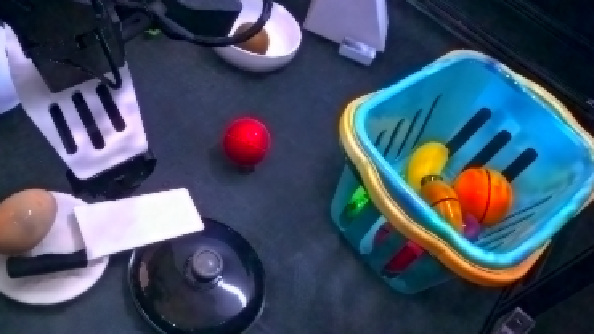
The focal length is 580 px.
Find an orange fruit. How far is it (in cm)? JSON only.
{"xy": [503, 191], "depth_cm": 58.7}
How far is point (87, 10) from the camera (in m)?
0.282
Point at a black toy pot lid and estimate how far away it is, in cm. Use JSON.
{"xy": [206, 299], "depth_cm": 46.6}
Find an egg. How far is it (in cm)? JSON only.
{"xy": [26, 209], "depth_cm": 43.6}
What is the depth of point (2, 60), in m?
0.508
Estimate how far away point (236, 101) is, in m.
0.645
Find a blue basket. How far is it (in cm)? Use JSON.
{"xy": [575, 172], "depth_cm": 56.1}
